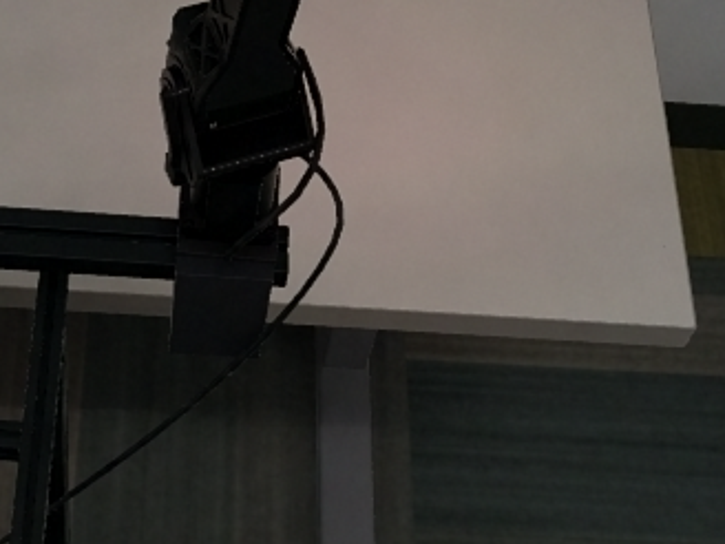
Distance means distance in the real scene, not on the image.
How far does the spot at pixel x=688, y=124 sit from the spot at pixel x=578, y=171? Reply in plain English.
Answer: The straight-line distance between the spot at pixel x=578, y=171 and the spot at pixel x=688, y=124 is 3.4 ft.
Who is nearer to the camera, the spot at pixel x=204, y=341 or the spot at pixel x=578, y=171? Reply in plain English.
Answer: Of the spot at pixel x=204, y=341 and the spot at pixel x=578, y=171, the camera is closer to the spot at pixel x=204, y=341.
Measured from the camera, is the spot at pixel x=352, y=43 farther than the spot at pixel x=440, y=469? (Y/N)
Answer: N
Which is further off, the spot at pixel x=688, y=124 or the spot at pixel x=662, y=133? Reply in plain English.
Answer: In this photo, of the spot at pixel x=688, y=124 and the spot at pixel x=662, y=133, the more distant one is the spot at pixel x=688, y=124.
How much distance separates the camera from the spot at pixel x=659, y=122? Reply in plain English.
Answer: The spot at pixel x=659, y=122 appears at a camera distance of 4.9 ft.
